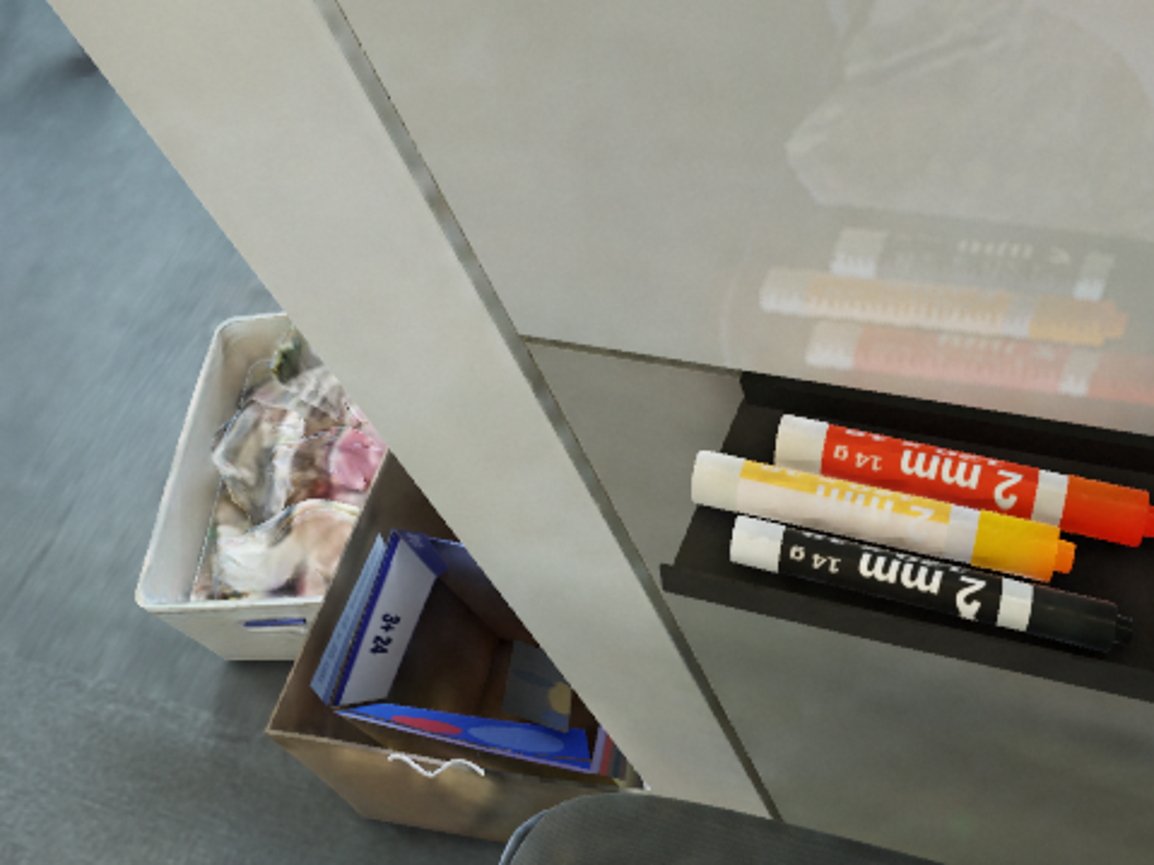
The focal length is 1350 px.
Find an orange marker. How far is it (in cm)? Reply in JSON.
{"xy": [750, 478], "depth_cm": 43.5}
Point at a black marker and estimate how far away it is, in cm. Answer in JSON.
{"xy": [849, 572], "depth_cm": 41.1}
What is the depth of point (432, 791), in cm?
121.9
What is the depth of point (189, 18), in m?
0.397
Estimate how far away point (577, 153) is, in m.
0.388
